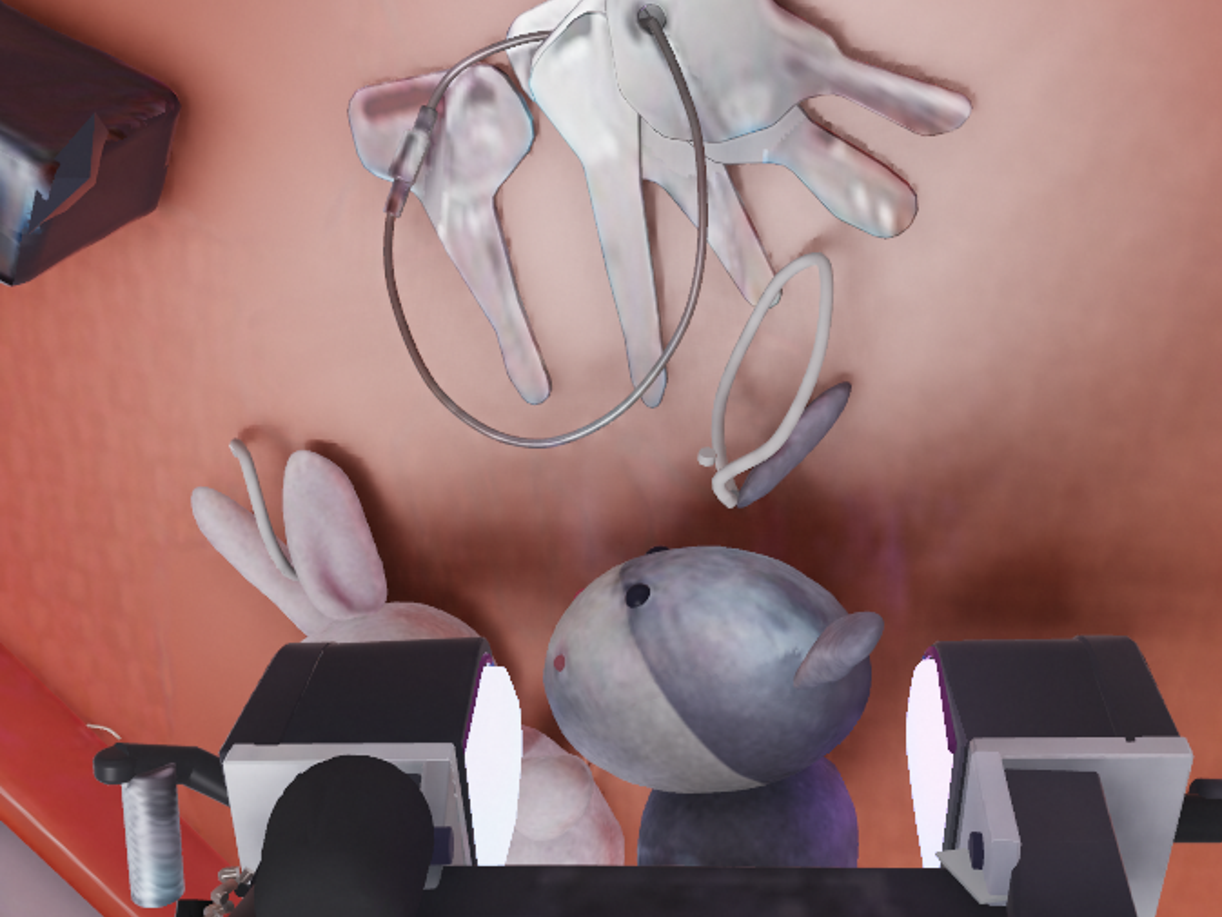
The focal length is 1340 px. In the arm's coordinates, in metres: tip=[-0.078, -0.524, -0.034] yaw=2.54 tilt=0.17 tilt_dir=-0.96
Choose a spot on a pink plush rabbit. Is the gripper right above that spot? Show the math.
Pink plush rabbit: pixel (329, 583)
Spot straight below the gripper: (726, 634)
Offset right in the image ≈ -0.064 m
Offset up in the image ≈ 0.003 m
Image right, in the arm's axes = (cos(yaw), sin(yaw)) = (cos(2.54), sin(2.54)) = (-0.824, 0.566)
Image up, in the arm's axes = (-sin(yaw), cos(yaw)) = (-0.566, -0.824)
Move = offset right × image right + offset up × image up = -0.064 × (-0.824, 0.566) + 0.003 × (-0.566, -0.824) = (0.051, -0.039) m
Goal = tip + move = (-0.078, -0.524) + (0.051, -0.039) = (-0.027, -0.563) m
Distance to move = √(0.051² + (-0.039)²) = 0.064 m
Lined up (within 0.02 m)? 0.064 ≥ 0.02, so no
